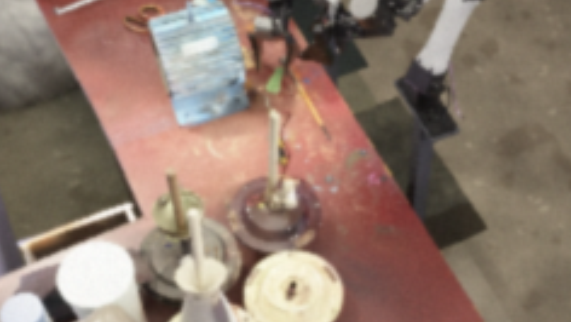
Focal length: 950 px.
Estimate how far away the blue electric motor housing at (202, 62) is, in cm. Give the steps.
Actual span ≈ 26.9 cm
Edges: (184, 9), (220, 115)
Apparent span = √((220 - 184)² + (115 - 9)²) = 112 px
Distance = focal length × actual span / apparent span = 950 × 26.9 / 112 = 228.2 cm
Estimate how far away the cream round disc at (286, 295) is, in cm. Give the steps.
Actual span ≈ 20.6 cm
Edges: (244, 295), (342, 295)
Apparent span = 342 - 244 = 98 px
Distance = focal length × actual span / apparent span = 950 × 20.6 / 98 = 199.7 cm
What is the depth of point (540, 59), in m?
3.836
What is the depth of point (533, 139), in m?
3.609
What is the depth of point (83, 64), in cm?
244.0
